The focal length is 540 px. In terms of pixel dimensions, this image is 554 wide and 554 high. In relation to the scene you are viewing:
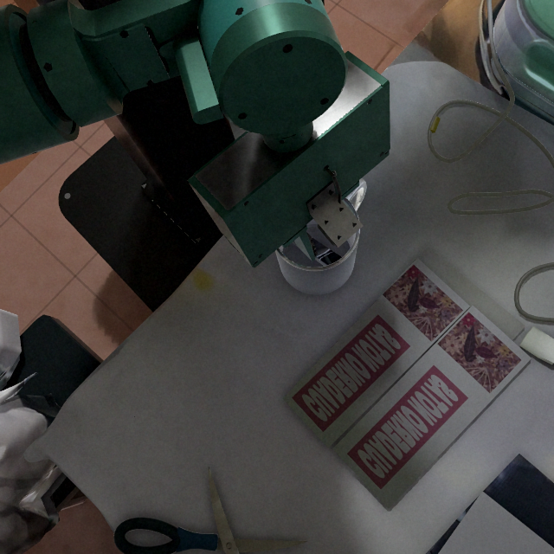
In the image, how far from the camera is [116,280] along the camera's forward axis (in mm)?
1415

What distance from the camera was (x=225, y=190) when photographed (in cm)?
36.3

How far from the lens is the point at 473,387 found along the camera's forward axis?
21.47 inches

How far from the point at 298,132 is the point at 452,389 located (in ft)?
1.08

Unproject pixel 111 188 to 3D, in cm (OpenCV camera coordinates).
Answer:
(-32.9, -17.6, 106.4)

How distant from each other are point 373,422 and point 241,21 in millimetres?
437

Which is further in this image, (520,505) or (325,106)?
(520,505)

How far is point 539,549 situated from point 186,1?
1.776ft

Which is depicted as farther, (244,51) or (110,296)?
(110,296)

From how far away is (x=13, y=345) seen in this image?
2.948 ft

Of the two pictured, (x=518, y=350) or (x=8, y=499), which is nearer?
(x=518, y=350)

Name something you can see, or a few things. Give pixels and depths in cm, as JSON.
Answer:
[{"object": "white printed rectangle", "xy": [489, 359], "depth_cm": 55.1}, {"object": "black flat rectangle", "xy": [518, 482], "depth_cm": 52.1}, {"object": "power cord", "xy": [502, 117], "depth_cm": 59.2}, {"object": "scissors", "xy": [178, 534], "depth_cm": 53.1}, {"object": "small white block", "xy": [543, 351], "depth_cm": 54.4}]

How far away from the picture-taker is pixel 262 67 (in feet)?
0.66

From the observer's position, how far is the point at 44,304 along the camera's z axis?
141.6cm

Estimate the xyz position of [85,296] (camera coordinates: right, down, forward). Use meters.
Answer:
(-0.504, 0.051, 1.412)

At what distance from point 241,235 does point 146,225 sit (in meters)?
0.69

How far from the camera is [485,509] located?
51.4cm

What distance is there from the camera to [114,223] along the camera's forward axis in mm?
1044
